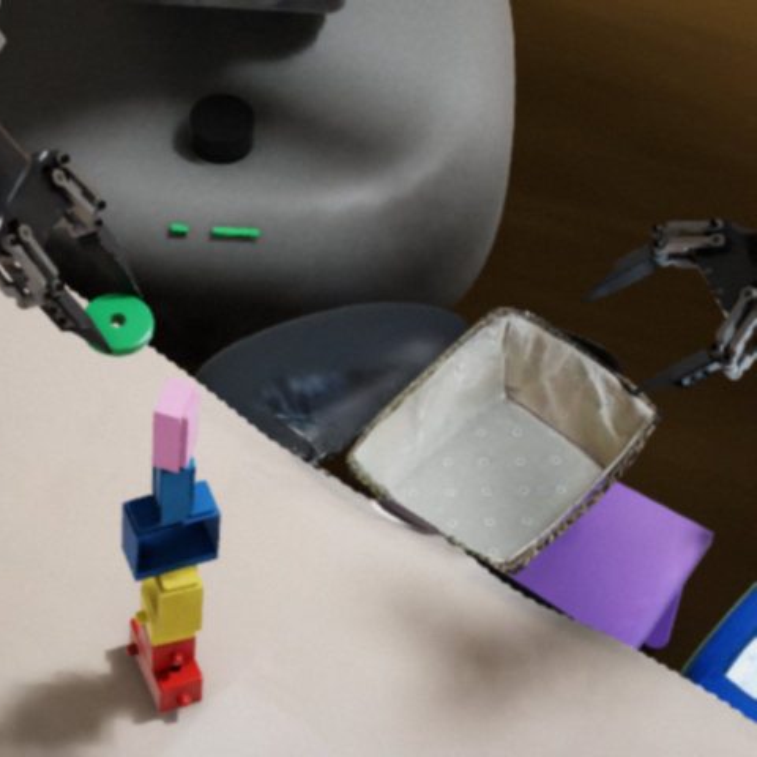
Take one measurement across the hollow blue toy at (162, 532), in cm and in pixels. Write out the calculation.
Real size ≈ 7.8 cm
Edges: (121, 544), (220, 516)
Size in pixels = √((220 - 121)² + (544 - 516)²) = 103 px
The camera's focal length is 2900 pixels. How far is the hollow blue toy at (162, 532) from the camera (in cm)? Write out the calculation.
Distance from the camera = focal length × real size / size in pixels = 2900 × 7.8 / 103 = 219.6 cm
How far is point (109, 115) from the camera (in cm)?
268.5
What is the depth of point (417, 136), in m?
2.684
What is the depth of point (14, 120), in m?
2.688
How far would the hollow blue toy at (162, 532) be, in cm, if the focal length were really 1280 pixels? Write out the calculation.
Distance from the camera = focal length × real size / size in pixels = 1280 × 7.8 / 103 = 96.9 cm
